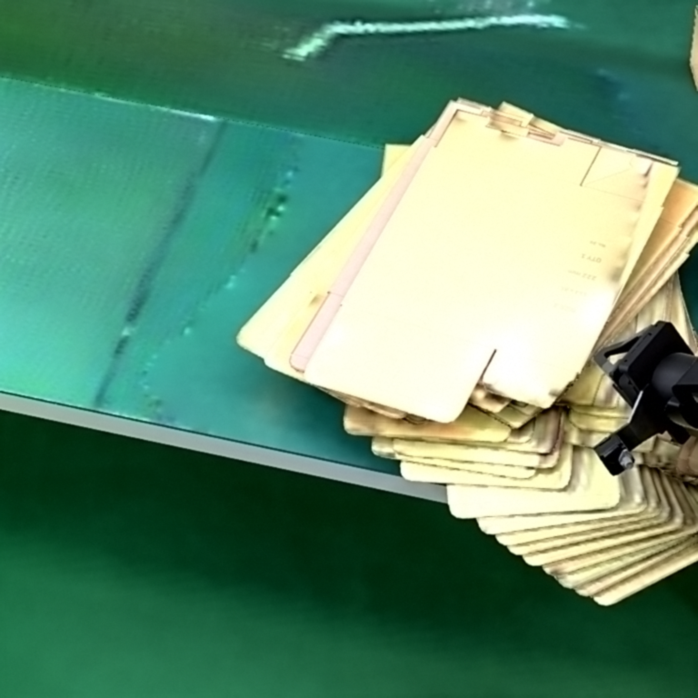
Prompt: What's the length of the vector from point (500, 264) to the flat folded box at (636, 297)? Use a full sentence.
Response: The segment joining point (500, 264) and the flat folded box at (636, 297) has a length of 14 cm.

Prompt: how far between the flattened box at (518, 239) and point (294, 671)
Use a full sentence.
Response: As the crow flies, the flattened box at (518, 239) to point (294, 671) is 85 cm.

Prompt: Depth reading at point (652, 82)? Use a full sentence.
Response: Relative to the camera, point (652, 82) sits at a depth of 298 cm.

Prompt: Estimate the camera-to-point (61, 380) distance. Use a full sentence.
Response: Point (61, 380) appears at a camera distance of 274 cm.

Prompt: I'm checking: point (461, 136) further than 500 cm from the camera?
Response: nope

